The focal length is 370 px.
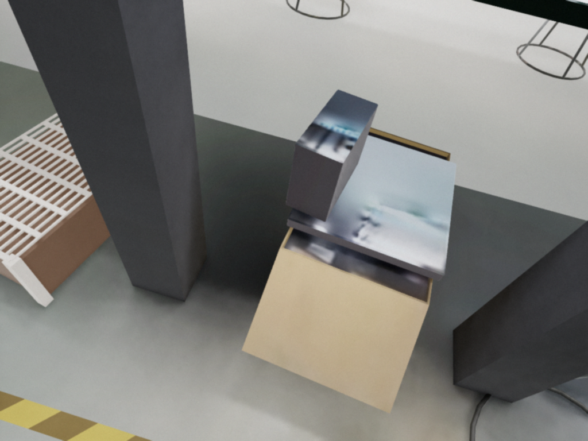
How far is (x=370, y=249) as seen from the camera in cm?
72.5

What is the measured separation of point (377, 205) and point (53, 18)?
0.618 metres

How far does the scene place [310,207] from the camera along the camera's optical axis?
0.735m

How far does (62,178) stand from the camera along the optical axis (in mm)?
933

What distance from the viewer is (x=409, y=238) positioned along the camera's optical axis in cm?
75.0

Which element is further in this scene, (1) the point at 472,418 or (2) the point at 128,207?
(1) the point at 472,418

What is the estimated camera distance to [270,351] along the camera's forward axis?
0.718 m

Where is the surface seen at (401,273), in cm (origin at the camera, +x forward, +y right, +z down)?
(73.7, 21.3, 10.5)

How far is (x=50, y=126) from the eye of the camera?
1.009 metres

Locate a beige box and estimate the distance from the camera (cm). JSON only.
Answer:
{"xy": [327, 322], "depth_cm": 70.9}

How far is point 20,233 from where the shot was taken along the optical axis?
0.796 m

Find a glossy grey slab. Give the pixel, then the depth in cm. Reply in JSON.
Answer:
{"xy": [409, 196], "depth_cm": 82.5}

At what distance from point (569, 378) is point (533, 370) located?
0.063 metres

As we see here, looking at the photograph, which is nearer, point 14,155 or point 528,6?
point 528,6

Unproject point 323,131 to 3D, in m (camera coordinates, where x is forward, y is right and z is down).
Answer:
(0.669, 0.053, -0.159)

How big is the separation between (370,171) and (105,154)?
21.50 inches

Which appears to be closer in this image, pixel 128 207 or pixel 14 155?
pixel 128 207

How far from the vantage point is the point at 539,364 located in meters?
0.712

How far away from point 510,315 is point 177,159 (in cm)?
70.2
